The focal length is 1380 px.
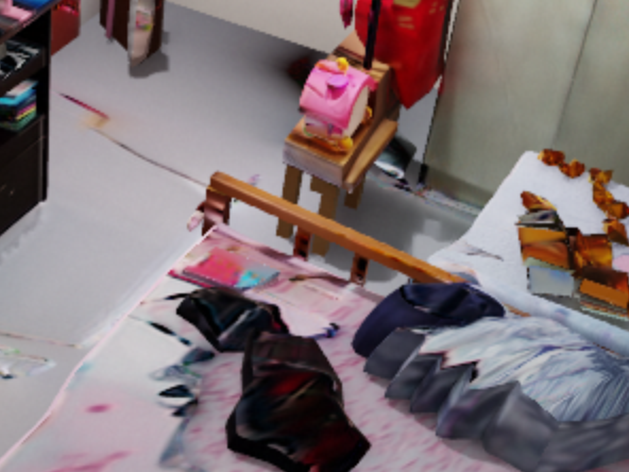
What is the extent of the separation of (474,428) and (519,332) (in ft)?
0.746

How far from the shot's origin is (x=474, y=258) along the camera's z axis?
125.13 inches

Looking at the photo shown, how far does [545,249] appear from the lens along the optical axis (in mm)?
3118

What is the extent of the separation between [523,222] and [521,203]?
20.4cm

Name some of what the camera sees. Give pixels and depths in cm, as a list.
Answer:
- wooden bed rail (347, 239): 304.0 cm
- crumpled blanket (500, 371): 274.3 cm
- dark crumpled cloth (264, 422): 264.1 cm
- dark navy cloth (381, 324): 285.4 cm

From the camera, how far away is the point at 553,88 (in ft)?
12.897

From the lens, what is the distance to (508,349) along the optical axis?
109.88 inches

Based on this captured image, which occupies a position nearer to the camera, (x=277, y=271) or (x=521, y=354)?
(x=521, y=354)

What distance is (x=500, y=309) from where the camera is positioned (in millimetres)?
2910

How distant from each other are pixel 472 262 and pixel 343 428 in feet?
2.160

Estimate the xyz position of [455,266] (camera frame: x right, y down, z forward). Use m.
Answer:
(0.302, 0.067, 3.005)

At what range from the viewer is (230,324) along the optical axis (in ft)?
9.443

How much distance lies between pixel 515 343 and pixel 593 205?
0.730 metres

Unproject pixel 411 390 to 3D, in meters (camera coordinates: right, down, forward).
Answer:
(0.193, 0.310, 2.796)

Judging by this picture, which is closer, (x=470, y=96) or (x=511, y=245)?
(x=511, y=245)

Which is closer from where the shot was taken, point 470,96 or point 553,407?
point 553,407

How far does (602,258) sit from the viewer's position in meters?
3.241

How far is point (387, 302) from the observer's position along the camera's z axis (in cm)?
285.6
